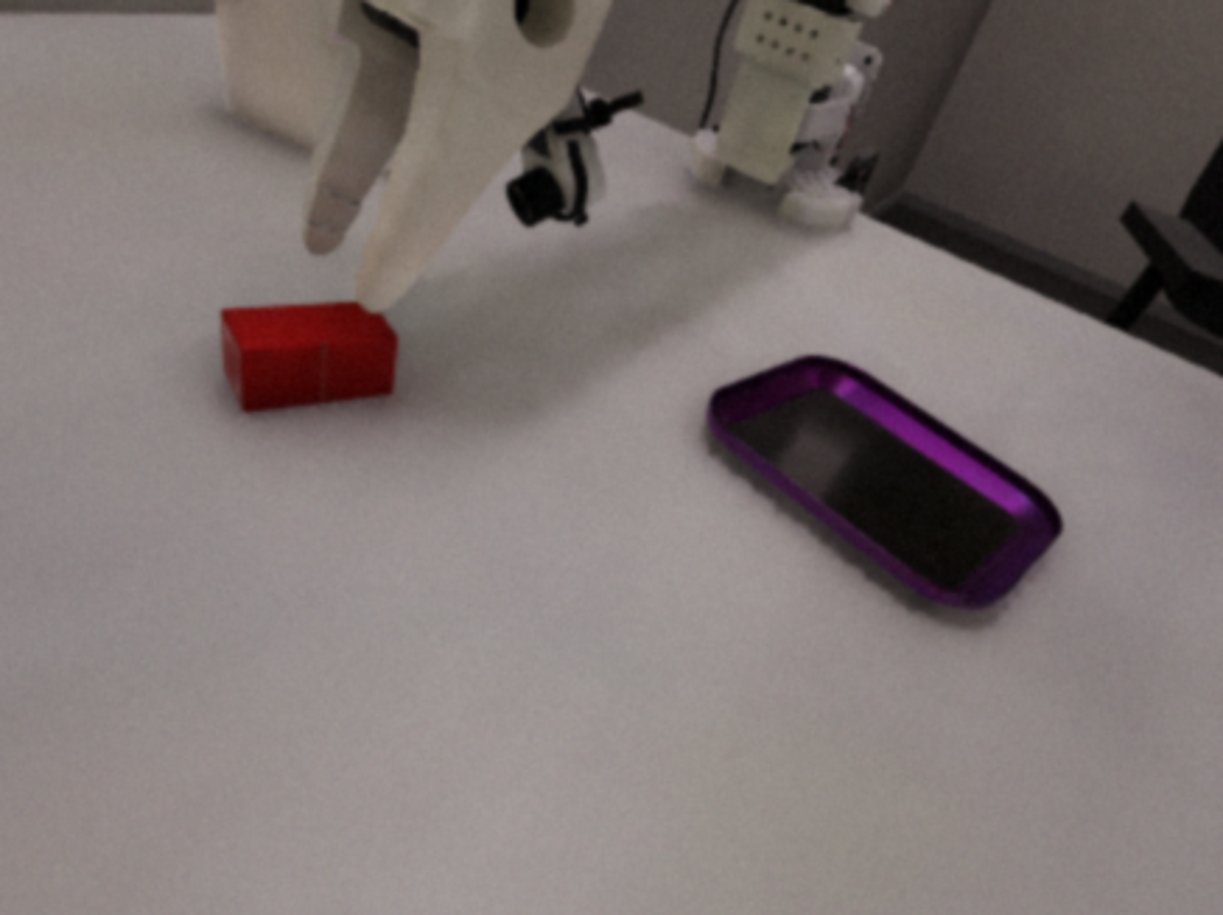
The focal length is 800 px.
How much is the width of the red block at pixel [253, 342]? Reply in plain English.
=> I'd estimate 2.7 cm.
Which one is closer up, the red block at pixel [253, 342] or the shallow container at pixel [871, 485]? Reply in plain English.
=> The red block.
